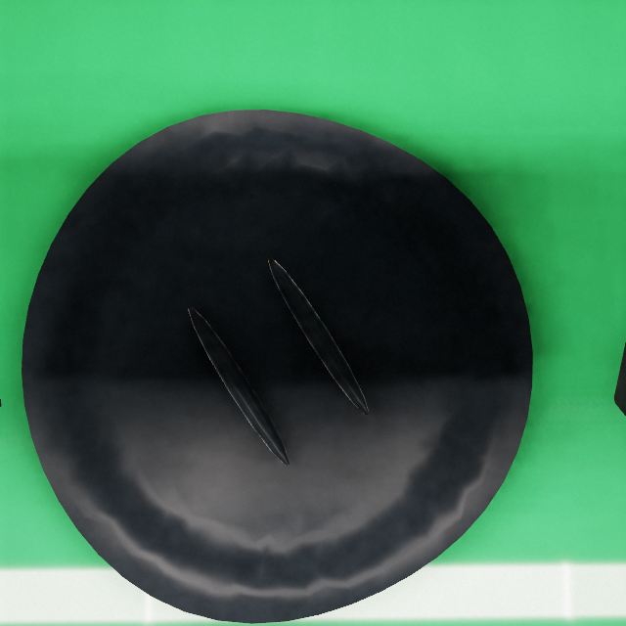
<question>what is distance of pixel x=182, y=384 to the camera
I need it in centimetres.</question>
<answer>11</answer>
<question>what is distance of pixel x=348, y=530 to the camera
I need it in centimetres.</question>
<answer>11</answer>
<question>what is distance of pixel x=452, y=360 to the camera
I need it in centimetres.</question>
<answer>11</answer>
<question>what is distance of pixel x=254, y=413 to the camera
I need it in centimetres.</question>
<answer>10</answer>
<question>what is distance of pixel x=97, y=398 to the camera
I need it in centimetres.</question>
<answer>11</answer>
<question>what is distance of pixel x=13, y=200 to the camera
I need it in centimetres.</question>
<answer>11</answer>
